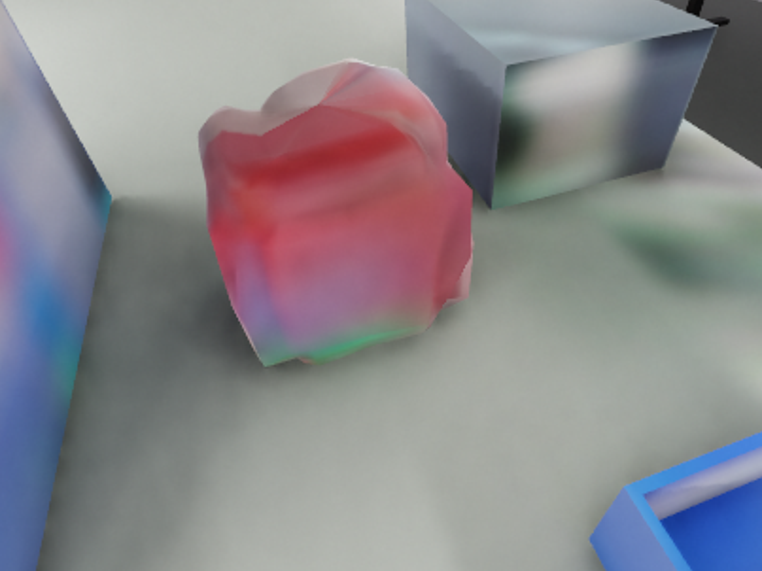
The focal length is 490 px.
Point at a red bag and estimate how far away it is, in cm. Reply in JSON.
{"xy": [307, 276], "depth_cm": 15.5}
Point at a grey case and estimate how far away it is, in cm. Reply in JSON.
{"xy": [509, 97], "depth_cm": 21.8}
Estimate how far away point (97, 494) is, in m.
0.16
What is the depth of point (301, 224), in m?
0.15
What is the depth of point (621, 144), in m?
0.26
